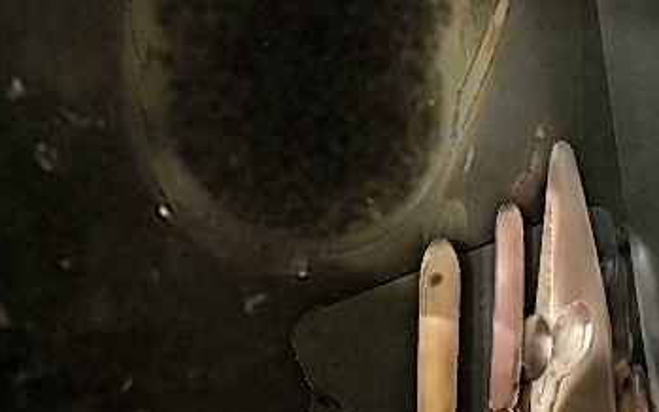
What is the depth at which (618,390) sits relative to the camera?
0.689ft

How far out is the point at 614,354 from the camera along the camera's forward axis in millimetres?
208

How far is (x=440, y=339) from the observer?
19.5 cm

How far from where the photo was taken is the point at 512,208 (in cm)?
19.1

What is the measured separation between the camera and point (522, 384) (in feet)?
0.693

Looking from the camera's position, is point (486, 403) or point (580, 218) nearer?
point (580, 218)

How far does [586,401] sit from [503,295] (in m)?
0.072

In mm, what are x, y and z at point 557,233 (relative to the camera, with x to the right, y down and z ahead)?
(106, 14, 199)

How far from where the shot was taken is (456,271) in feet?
0.627

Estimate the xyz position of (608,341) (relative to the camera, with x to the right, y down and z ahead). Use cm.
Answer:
(13.3, 6.7, 19.7)

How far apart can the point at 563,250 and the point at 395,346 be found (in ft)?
0.299

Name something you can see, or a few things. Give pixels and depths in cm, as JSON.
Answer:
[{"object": "teaspoon", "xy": [529, 369], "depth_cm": 20.8}, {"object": "knife", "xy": [578, 337], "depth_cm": 20.1}]

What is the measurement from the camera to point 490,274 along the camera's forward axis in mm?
205

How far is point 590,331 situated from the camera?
199mm

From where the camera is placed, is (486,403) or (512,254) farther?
(486,403)

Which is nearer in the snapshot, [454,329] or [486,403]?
[454,329]

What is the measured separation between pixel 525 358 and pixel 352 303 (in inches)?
3.57
